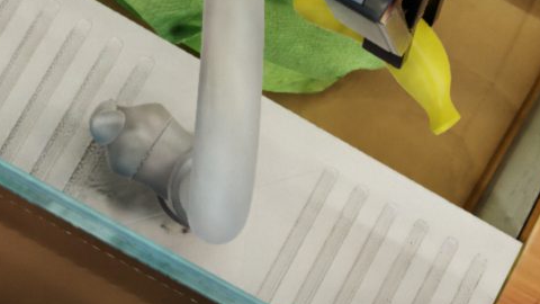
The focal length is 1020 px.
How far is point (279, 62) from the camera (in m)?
0.57
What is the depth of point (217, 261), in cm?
51.2
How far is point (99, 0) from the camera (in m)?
0.61
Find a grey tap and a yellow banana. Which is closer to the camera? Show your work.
Grey tap: pixel (107, 121), depth: about 40.5 cm
Yellow banana: pixel (431, 83), depth: about 48.3 cm
Comparison: 40.5 < 48.3
Closer: grey tap
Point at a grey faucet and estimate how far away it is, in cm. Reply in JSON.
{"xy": [224, 171], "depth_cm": 30.5}
